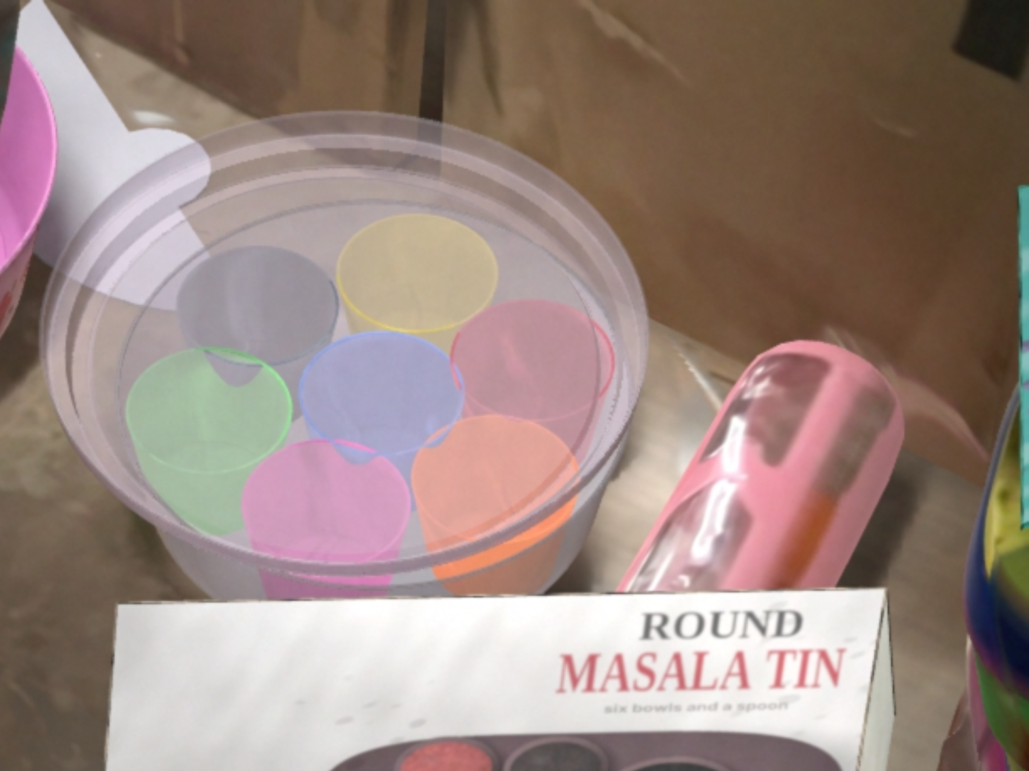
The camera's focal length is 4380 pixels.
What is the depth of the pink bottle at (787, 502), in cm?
184.3
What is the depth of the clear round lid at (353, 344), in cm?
187.5
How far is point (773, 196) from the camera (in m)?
1.88
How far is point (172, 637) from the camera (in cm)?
175.6
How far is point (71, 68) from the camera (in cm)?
208.0
